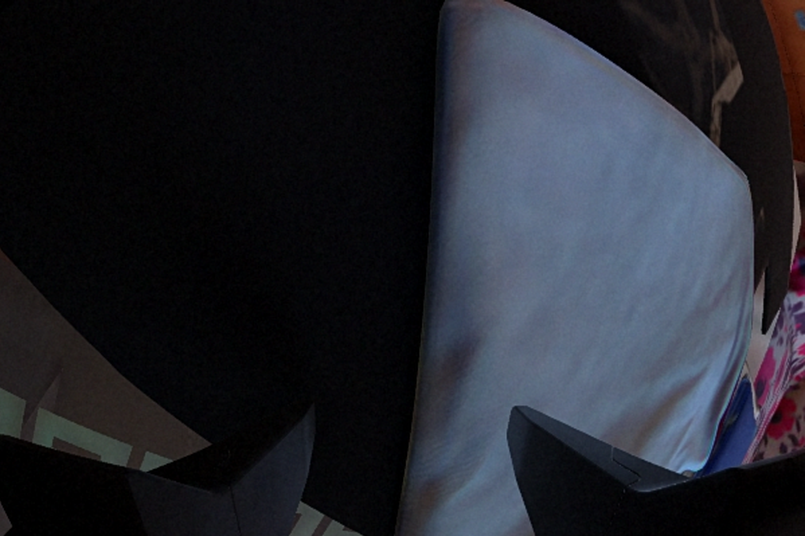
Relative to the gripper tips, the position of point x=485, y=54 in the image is higher.
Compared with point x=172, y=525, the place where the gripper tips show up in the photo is higher.
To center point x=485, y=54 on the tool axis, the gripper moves 2 centimetres to the right and 10 centimetres up.
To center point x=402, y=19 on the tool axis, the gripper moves 0 centimetres to the left and 11 centimetres up.
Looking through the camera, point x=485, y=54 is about 9 centimetres away.
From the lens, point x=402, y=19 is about 9 centimetres away.
